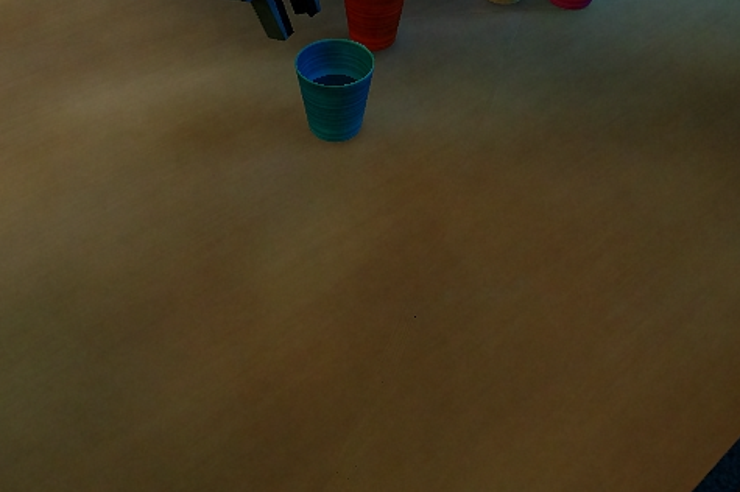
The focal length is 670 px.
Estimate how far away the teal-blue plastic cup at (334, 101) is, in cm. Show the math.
Real size ≈ 10.3 cm
Opposite edges: (334, 38), (334, 141)
Apparent size = 141 - 38 = 103 px
Distance from the camera = focal length * real size / apparent size = 670 * 10.3 / 103 = 67.0 cm
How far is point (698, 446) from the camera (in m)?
0.461
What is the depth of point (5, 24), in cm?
85.5
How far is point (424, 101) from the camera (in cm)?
72.8
